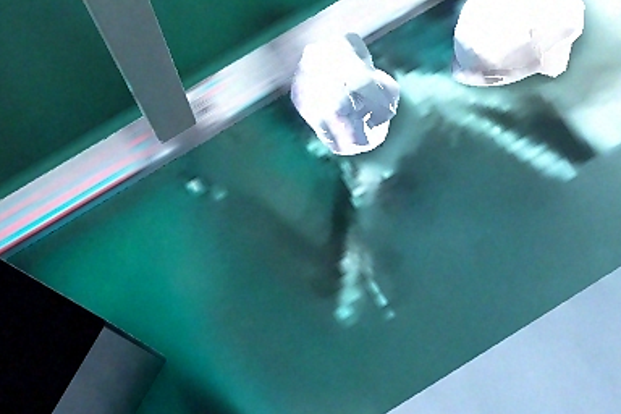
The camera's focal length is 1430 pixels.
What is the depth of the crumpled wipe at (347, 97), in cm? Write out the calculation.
Physical size ~ 11.2 cm
Edge pixels: (305, 46), (383, 141)
Size in pixels = sqrt((383 - 305)**2 + (141 - 46)**2) = 123 px
Depth = focal length * physical size / size in pixels = 1430 * 11.2 / 123 = 130.2 cm
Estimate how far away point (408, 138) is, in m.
1.296
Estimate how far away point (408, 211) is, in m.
1.285
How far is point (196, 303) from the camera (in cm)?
127.3
